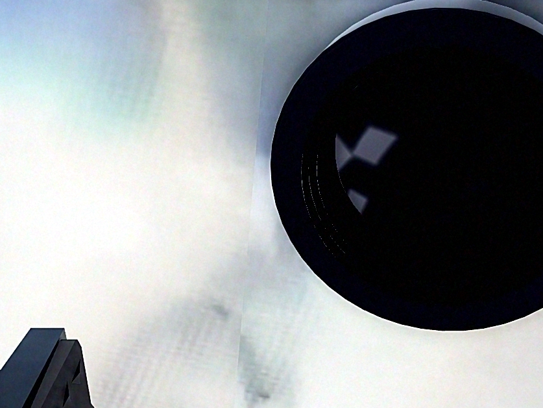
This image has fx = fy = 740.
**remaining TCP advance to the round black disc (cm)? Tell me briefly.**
Roughly 6.2 centimeters ahead of the tips.

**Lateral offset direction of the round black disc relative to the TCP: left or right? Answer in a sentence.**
I'm going with right.

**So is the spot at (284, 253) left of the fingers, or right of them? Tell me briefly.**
Left!

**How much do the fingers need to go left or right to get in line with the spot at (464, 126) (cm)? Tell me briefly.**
For the spot at (464, 126): 2.0 centimeters right.

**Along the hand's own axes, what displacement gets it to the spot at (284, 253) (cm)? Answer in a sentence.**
Move the gripper 1.7 centimeters left, 2.4 centimeters down and 7.2 centimeters forward.

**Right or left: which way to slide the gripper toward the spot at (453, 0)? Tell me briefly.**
Right, judging by the image.

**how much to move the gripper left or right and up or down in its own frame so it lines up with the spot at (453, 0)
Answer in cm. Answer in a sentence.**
To center the spot at (453, 0) on the tool axis, the gripper moves 1.5 centimeters right and 3.9 centimeters up.

